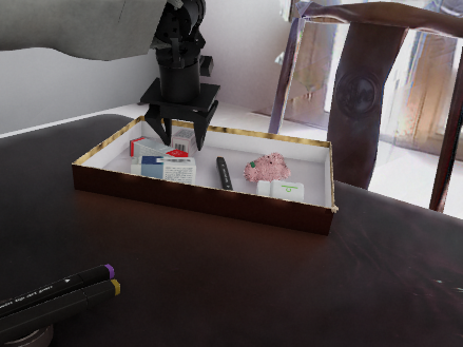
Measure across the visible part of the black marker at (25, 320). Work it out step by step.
Actual size ≈ 1.6 cm
Opposite edges: (22, 310), (30, 332)
Size in the image = √((30 − 22)² + (332 − 310)²) = 23 px
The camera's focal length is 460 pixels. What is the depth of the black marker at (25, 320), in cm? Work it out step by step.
Depth = focal length × actual size / size in the image = 460 × 1.6 / 23 = 32.0 cm
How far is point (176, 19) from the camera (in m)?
0.560
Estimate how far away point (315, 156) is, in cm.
73.5
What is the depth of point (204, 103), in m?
0.639
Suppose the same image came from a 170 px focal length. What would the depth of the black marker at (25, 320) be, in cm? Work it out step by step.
Depth = focal length × actual size / size in the image = 170 × 1.6 / 23 = 11.8 cm
